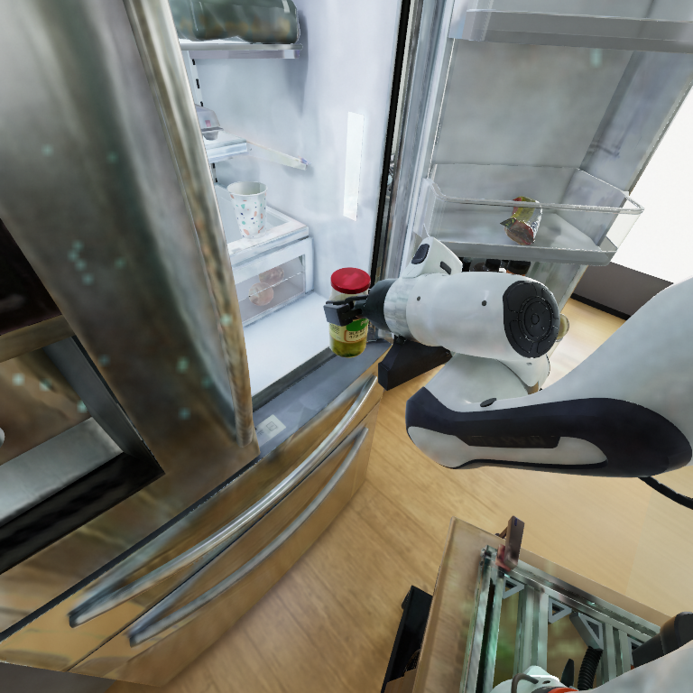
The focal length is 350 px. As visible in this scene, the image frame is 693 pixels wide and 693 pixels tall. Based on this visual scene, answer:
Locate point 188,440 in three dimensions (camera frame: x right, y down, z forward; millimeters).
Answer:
(-233, 139, 512)

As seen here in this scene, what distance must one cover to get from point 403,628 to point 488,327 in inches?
44.24

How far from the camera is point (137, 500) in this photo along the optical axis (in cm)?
50.5

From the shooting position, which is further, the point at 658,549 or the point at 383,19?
the point at 658,549

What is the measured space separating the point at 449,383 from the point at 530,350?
8.7 centimetres

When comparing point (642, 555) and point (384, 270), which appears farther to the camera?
point (642, 555)

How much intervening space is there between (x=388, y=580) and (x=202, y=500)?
957 mm

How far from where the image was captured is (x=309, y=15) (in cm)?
63.3

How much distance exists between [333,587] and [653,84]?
1556 millimetres

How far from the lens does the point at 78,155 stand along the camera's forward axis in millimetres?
261

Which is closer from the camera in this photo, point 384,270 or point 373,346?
point 384,270

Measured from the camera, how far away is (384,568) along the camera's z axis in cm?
129.8

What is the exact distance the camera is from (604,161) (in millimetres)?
656

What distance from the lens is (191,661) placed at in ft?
3.483

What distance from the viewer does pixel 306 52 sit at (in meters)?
0.675

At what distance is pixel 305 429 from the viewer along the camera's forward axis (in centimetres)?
77.1

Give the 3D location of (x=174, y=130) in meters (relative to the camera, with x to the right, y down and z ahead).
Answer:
(-0.122, -0.154, 0.247)

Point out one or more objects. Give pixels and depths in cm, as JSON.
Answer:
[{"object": "paper cup", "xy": [246, 216], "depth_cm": 80.2}, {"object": "refrigerator drawer", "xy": [180, 642], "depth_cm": 91.3}]
